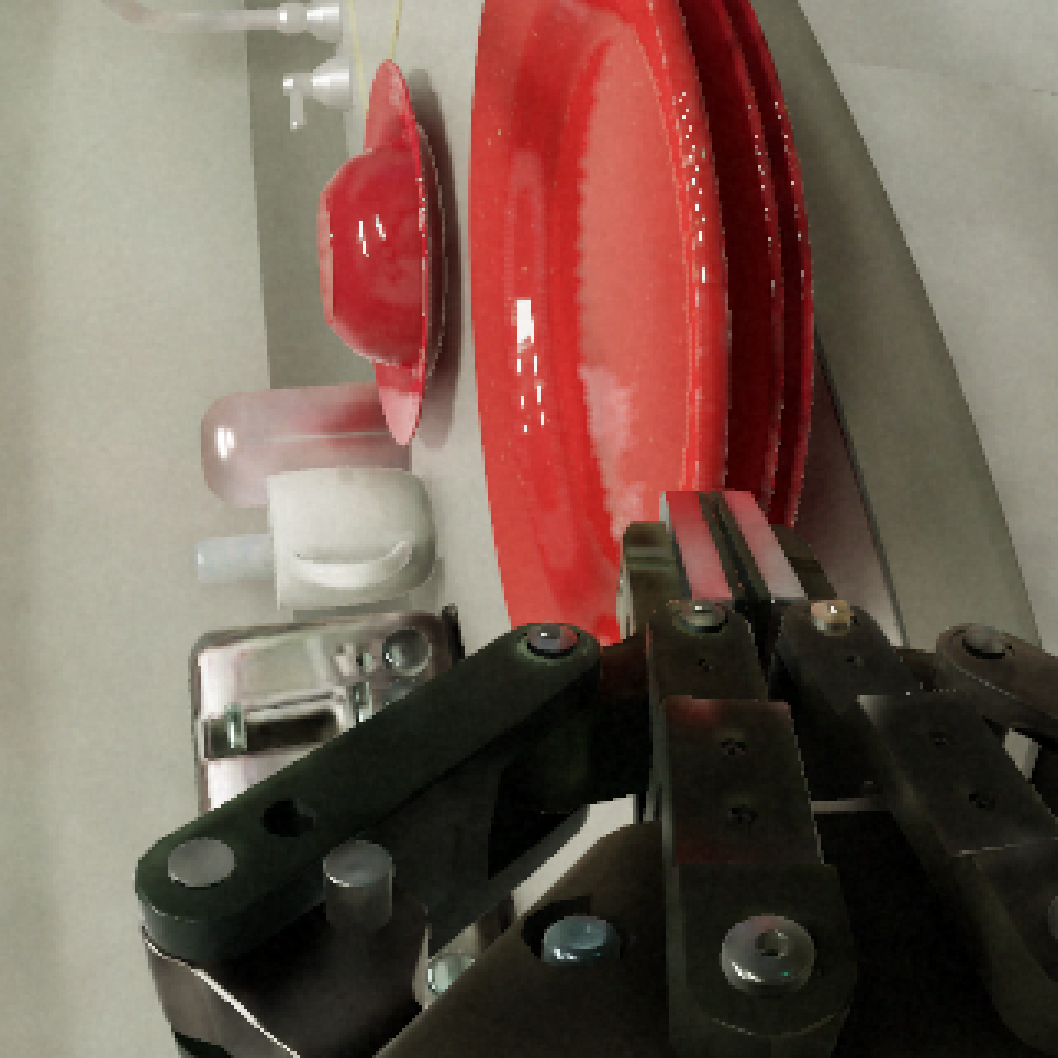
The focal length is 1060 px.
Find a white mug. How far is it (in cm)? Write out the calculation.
Pixel: (360, 515)
Endpoints: (270, 542), (434, 527)
Apparent size = sqrt((434 - 270)^2 + (542 - 527)^2) = 165 px
Actual size ≈ 11.2 cm
Depth = focal length * actual size / apparent size = 1060 * 11.2 / 165 = 72.0 cm
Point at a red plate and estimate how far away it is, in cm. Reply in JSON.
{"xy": [565, 311], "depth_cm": 35.6}
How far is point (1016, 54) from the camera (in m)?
0.34
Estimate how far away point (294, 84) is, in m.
0.98
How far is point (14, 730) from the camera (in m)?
0.79
